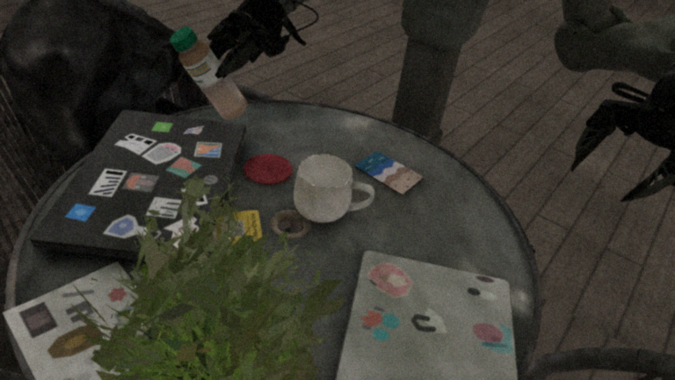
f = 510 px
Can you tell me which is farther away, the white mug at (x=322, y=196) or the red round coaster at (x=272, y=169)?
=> the red round coaster
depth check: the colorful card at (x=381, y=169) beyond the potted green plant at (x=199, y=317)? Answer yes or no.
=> yes
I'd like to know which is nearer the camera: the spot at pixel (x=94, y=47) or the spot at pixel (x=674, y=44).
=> the spot at pixel (x=674, y=44)
